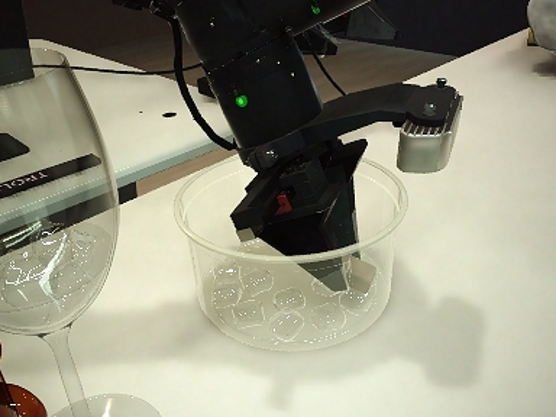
Q1. At what distance from the camera does the surface at 365,329 appear in cm? Digits only.
A1. 36.4

Q2. I need to know if the surface at 448,107 is closer than 20 centimeters to the camera.
A2. No.

Q3. Which is closest to the camera between the surface at 212,120 and the surface at 303,178?
A3. surface at 303,178

Q4. From the camera's point of view, is the surface at 264,416 more than 20 centimeters away?
A4. Yes.

Q5. Say which is nearer to the lens: the surface at 520,154 or the surface at 131,243.
A5. surface at 131,243

Q6. How far is it from the surface at 448,107 over to the surface at 520,154 in cm? Digits only.
A6. 33.6

